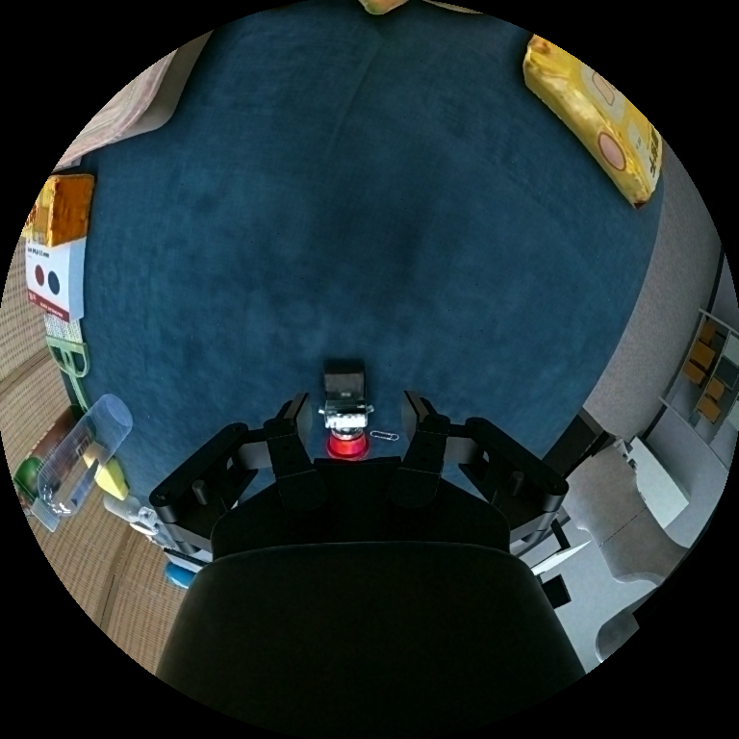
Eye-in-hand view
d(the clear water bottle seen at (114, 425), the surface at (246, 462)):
9.3in
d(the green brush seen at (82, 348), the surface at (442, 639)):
14.0in
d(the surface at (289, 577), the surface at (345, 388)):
6.8in
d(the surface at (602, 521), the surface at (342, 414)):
17.3in
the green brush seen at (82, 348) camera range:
6.1in
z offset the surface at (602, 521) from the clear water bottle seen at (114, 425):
2.2in
